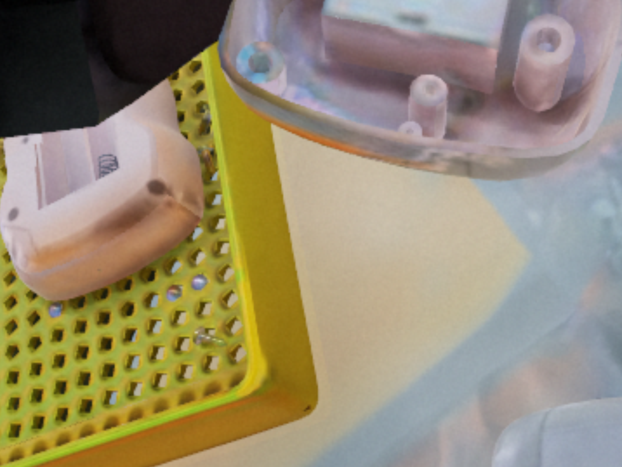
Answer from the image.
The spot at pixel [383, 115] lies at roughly 142 mm from the camera.
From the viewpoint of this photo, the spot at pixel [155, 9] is 116 mm away.
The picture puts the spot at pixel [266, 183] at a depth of 235 mm.
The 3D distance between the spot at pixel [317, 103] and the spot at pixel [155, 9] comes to 35 mm.
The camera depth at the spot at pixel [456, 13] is 133 mm.
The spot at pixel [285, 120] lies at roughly 130 mm from the camera.
